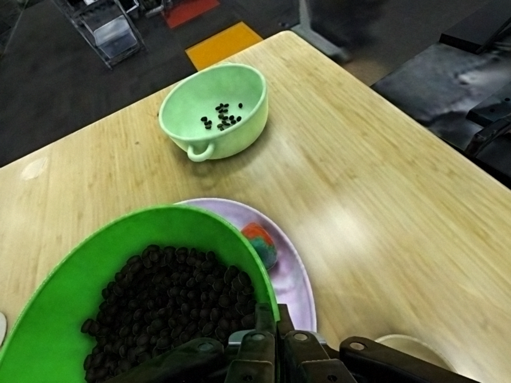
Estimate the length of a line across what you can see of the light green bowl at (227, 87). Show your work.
True span ≈ 14.1 cm
Opposite edges: (163, 130), (267, 95)
Span in pixels = √((267 - 163)² + (130 - 95)²) = 110 px
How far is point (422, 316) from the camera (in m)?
0.201
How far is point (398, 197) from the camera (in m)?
0.259
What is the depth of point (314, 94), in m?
0.376
